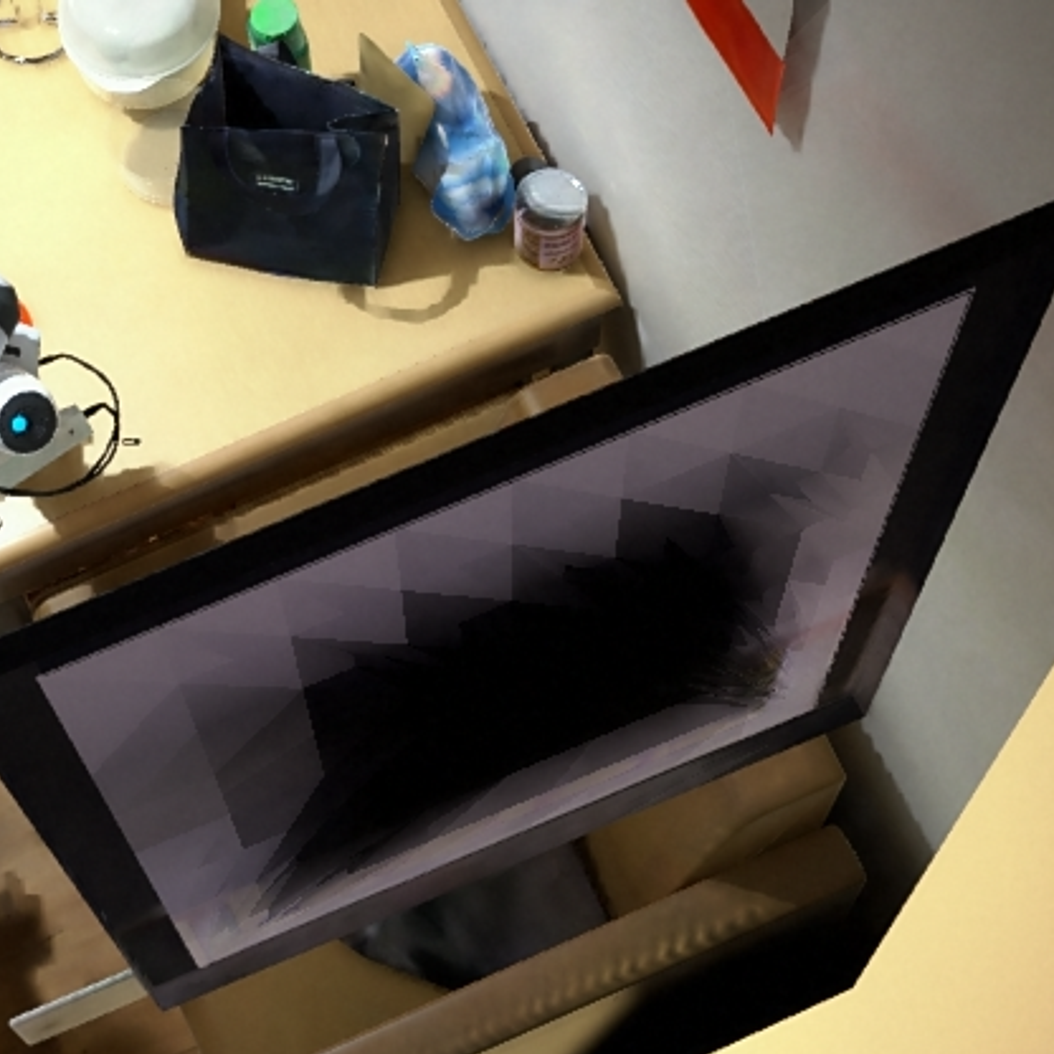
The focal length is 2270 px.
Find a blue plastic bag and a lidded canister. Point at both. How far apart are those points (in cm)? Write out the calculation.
Blue plastic bag: pixel (464, 198), depth ~ 274.8 cm
Lidded canister: pixel (561, 239), depth ~ 273.0 cm
Gap across the image ~ 12.5 cm
Depth gap = 274.8 - 273.0 = 1.8 cm
Straight-line distance = sqrt(gap across the image**2 + depth gap**2) = sqrt(12.5**2 + 1.8**2) = 12.6 cm
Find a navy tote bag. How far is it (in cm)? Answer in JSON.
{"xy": [267, 191], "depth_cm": 271.2}
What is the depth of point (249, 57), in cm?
268.2
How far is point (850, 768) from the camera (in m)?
2.757
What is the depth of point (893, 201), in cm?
191.0
